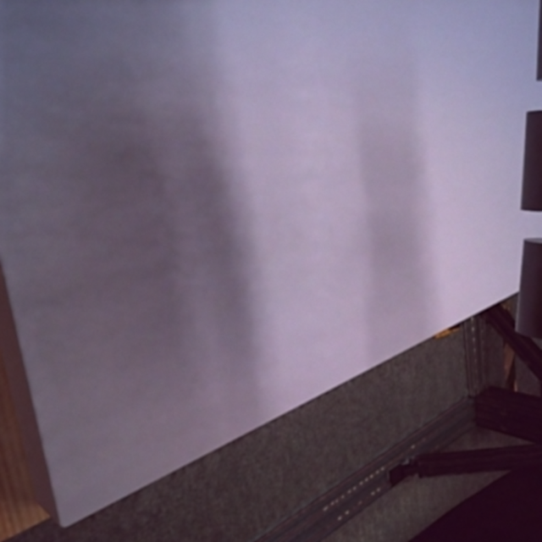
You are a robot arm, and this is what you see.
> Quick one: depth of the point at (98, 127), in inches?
6.5in
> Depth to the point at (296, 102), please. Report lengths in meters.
0.213m
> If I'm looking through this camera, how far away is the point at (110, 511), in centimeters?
89.3cm
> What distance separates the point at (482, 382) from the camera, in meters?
1.514m
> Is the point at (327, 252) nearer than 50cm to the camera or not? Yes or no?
yes
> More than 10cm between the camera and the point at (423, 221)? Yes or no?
yes
